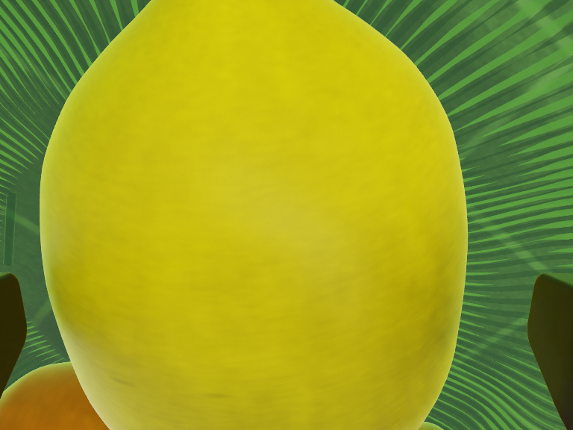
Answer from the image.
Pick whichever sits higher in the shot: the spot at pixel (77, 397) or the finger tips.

the finger tips

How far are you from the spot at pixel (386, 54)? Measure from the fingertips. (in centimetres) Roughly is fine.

4 centimetres

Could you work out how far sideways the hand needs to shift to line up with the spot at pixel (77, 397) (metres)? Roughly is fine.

left 0.05 metres

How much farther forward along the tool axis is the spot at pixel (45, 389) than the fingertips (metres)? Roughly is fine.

0.04 metres

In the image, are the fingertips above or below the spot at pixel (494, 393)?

above

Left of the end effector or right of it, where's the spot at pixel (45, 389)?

left

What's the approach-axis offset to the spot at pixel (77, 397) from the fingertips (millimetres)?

40 millimetres

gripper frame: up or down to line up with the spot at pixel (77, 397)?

down

